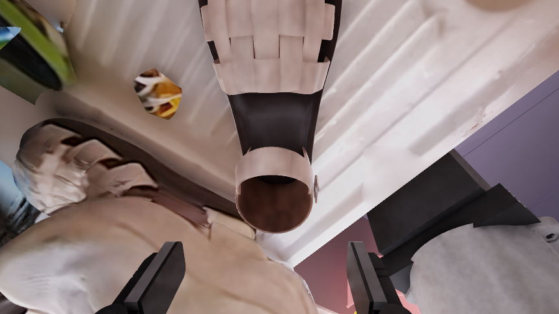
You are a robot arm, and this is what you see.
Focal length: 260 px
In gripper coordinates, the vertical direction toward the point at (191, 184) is down.
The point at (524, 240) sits 26.4 centimetres from the gripper's fingertips.
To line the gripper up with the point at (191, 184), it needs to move 8.6 centimetres to the left.
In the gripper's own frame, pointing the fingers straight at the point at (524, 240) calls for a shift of 23.7 centimetres to the right and 6.8 centimetres down.
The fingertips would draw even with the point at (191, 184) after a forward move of 11.9 centimetres.
